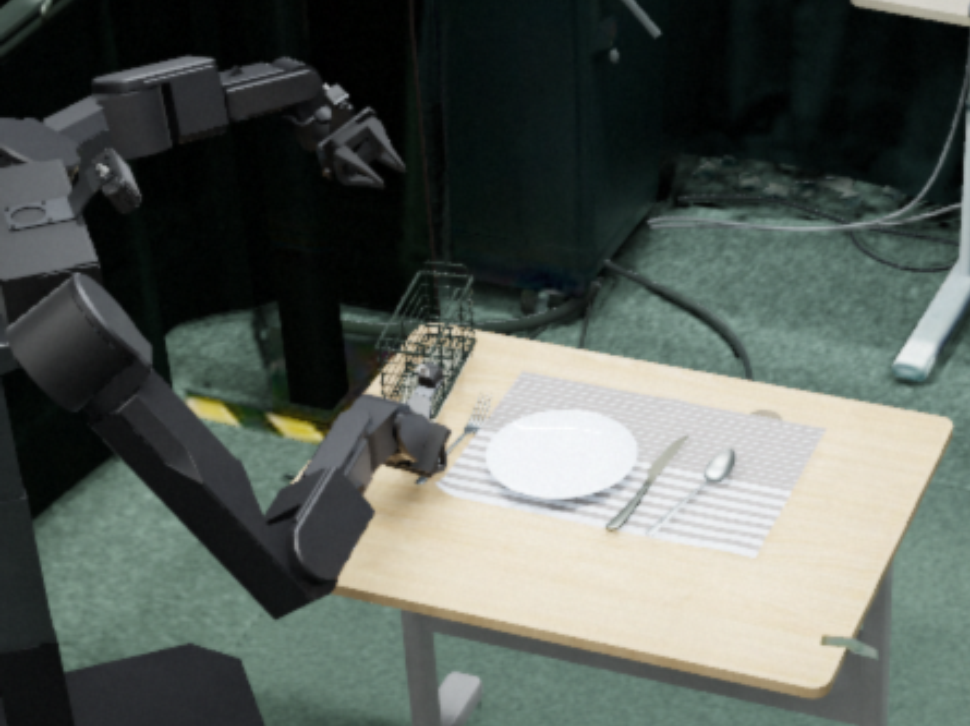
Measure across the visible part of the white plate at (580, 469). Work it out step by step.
Physical size ≈ 19.9 cm
Opposite edges: (486, 454), (635, 454)
Size in the image = 635 - 486 = 149 px
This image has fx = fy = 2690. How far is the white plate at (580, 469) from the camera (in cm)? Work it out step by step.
Distance = focal length * physical size / size in the image = 2690 * 19.9 / 149 = 359.3 cm
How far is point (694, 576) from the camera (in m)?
3.396
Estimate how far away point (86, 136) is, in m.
3.430
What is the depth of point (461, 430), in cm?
366.4
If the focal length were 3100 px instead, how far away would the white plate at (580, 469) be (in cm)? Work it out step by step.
Distance = focal length * physical size / size in the image = 3100 * 19.9 / 149 = 414.0 cm
